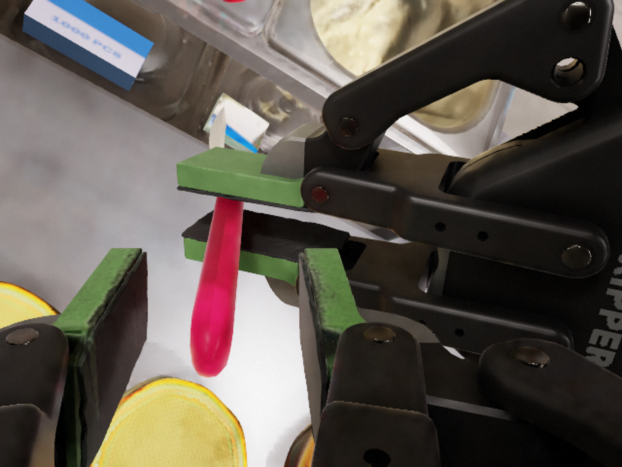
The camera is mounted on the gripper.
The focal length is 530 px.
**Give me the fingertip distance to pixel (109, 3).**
Close to 39.1cm.

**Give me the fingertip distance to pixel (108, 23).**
Close to 35.1cm.

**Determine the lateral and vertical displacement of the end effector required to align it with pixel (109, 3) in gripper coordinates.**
It's 11.5cm to the left and 9.6cm up in the gripper's frame.

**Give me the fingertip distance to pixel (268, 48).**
Close to 19.7cm.

